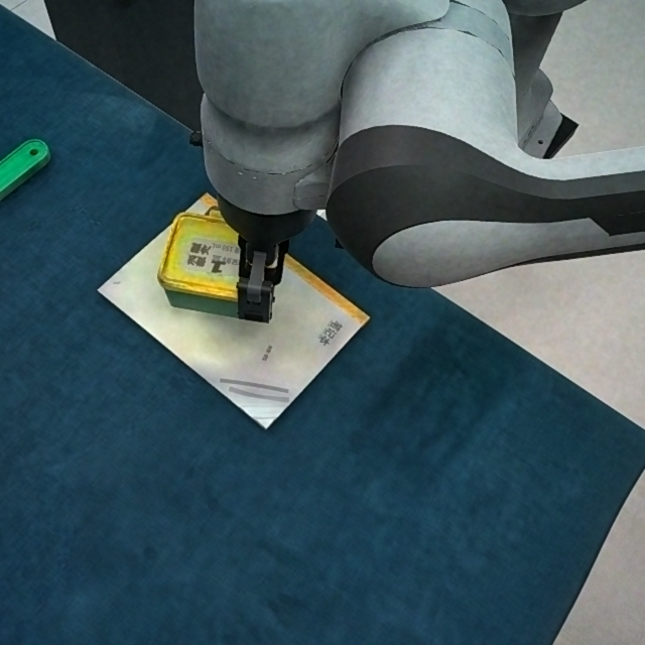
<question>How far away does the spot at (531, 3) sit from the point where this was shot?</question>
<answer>466 mm.</answer>
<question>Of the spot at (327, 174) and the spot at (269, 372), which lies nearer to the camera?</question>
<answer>The spot at (327, 174).</answer>
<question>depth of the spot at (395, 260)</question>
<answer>376 mm.</answer>
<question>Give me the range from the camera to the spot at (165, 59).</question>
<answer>1045 mm.</answer>
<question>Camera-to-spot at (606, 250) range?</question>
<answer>398 mm.</answer>
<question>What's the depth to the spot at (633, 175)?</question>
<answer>359 mm.</answer>
